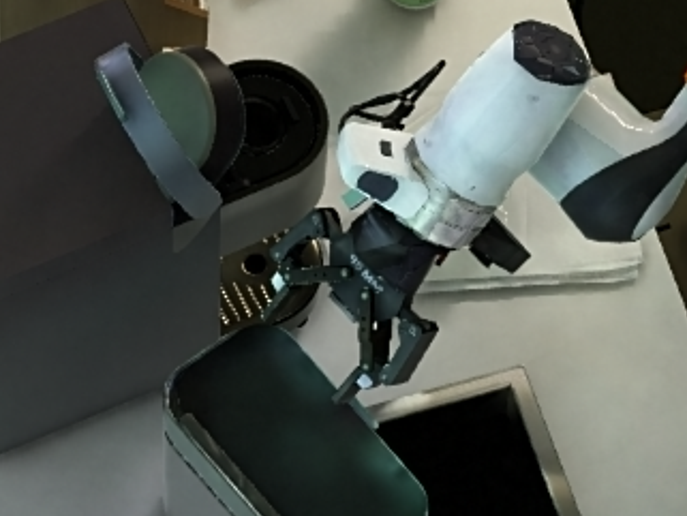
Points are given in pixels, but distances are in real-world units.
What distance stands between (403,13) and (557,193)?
2.162 feet

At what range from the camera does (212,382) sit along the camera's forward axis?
463.2 centimetres

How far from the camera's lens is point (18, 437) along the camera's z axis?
4.824m

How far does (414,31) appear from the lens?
198.52 inches

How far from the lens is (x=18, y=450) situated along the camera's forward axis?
15.883 ft

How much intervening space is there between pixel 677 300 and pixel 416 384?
0.802 ft

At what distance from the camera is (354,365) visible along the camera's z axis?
4.890 meters

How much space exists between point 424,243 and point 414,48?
2.146 feet

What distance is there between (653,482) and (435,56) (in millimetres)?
454

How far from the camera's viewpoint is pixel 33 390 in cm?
475.7

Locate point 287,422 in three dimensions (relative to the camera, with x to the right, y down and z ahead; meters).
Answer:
(-0.046, 0.135, 4.617)

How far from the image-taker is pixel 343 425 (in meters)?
4.618

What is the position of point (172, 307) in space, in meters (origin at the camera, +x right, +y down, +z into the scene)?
(-0.144, 0.041, 4.743)

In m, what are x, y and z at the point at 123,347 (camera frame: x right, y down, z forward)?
(-0.186, 0.076, 4.767)

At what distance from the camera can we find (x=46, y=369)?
15.529 feet

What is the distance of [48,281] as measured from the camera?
15.069ft
